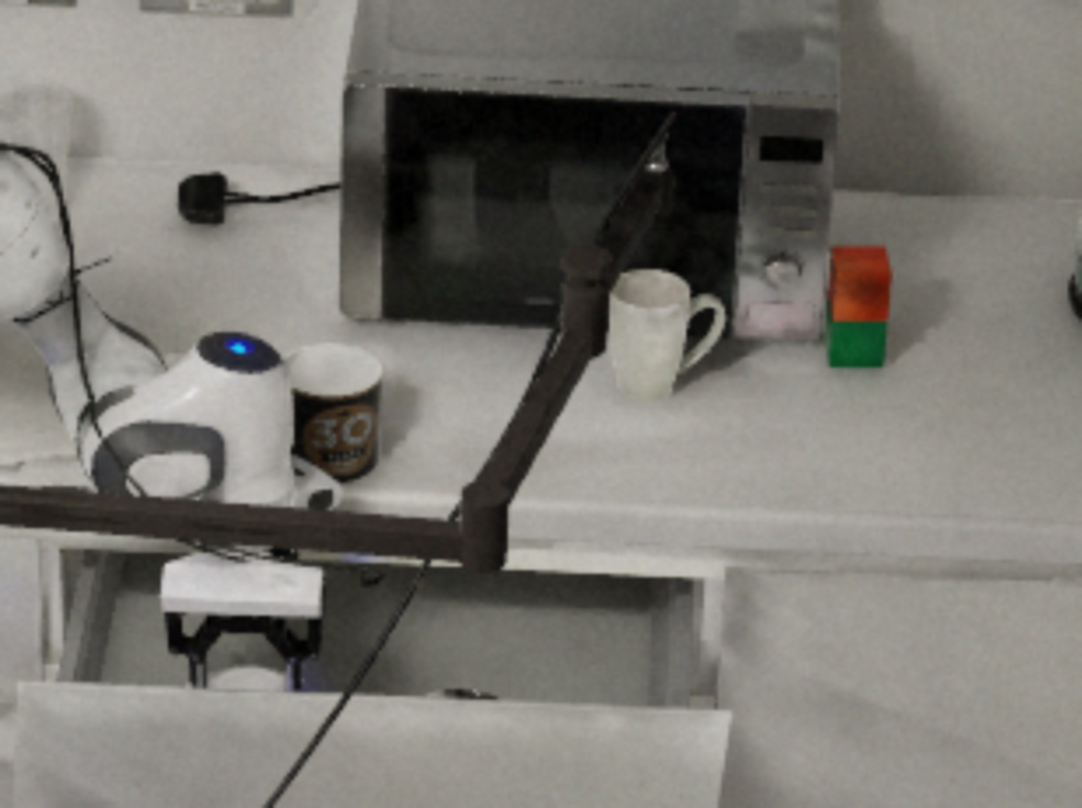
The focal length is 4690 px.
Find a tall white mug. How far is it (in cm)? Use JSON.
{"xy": [642, 323], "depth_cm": 411.1}
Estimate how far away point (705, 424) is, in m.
4.140
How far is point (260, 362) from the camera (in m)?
3.823
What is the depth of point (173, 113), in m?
4.499
